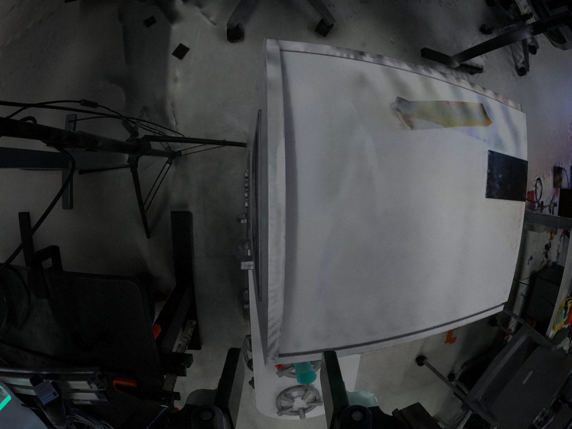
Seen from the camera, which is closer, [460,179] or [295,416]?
[460,179]

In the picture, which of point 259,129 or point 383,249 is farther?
point 383,249

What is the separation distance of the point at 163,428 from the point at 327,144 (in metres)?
0.187

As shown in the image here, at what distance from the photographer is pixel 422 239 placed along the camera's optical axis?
21.1 cm

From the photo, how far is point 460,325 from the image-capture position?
0.235 meters

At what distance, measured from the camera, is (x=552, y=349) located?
678 mm

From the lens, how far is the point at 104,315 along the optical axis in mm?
295

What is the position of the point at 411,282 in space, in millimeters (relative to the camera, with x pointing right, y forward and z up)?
(112, 215, -60)

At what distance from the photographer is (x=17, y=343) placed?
272 millimetres

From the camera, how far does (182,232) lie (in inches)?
37.10

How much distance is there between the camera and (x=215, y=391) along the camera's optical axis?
9.3 cm

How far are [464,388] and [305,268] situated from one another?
1.866m

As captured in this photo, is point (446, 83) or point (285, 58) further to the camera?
point (446, 83)

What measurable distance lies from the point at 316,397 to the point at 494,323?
4.899 ft

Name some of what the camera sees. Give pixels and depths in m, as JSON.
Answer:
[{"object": "teal cup", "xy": [307, 373], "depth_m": 0.594}, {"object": "office chair", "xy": [234, 31], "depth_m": 0.838}]

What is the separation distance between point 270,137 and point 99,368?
427 mm

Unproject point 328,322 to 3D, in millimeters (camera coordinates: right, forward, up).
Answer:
(35, 207, -89)

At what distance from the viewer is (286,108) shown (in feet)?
0.580
